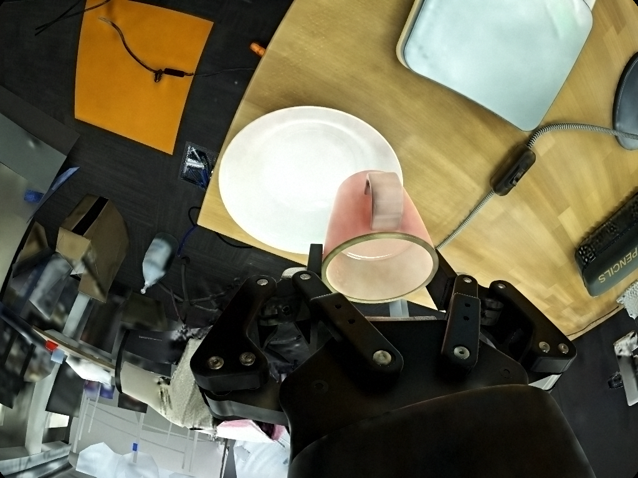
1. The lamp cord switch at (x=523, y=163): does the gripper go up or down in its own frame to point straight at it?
up
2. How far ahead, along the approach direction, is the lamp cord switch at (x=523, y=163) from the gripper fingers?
3.4 in
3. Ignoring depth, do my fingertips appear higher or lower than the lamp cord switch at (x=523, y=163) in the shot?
lower
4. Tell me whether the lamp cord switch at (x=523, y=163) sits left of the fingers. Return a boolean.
false
